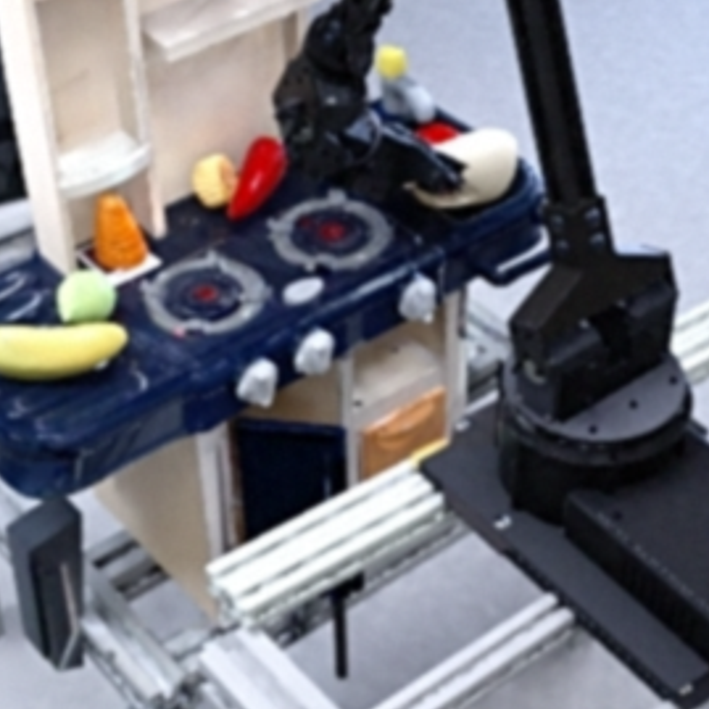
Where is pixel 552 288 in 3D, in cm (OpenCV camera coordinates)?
(10.3, -3.5, 89.1)

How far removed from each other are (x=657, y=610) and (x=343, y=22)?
0.369m

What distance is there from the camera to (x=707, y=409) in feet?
6.028

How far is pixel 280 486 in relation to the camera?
1.167m

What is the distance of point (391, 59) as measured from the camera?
4.190 ft

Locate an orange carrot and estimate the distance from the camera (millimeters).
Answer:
(119, 246), 1162 millimeters

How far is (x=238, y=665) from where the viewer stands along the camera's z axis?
93.8 centimetres

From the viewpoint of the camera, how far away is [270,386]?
109.8 centimetres

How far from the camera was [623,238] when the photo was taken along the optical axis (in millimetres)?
2071

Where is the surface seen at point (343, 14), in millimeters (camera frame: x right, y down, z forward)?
(-6, -197, 973)

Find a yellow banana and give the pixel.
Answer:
(56, 346)

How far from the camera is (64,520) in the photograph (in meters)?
1.197

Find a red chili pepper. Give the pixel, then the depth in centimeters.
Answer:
[254, 170], 121.7 centimeters

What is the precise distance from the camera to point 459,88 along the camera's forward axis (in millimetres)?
2340
